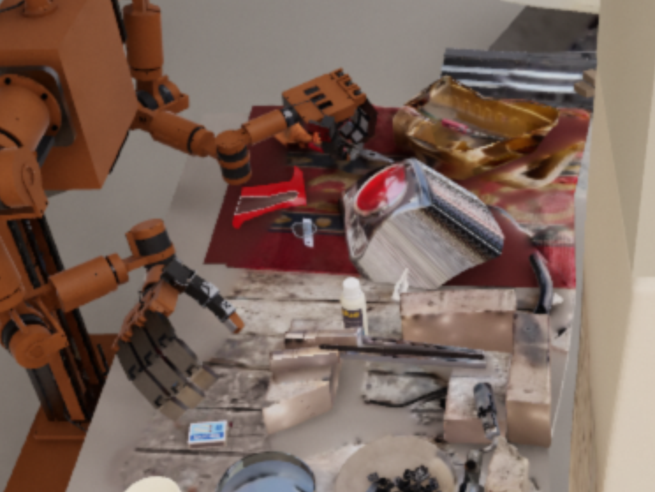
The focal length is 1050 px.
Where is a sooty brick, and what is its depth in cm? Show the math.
Pixel: (530, 367)
Edges: (528, 314), (528, 444)
Size in pixels = 444 − 314 = 130 px
True size ≈ 24.2 cm
Distance from the camera = focal length × true size ÷ size in pixels = 1050 × 24.2 ÷ 130 = 195.5 cm
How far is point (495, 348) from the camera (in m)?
2.012
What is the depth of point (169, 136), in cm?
232.9
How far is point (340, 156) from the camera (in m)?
2.383
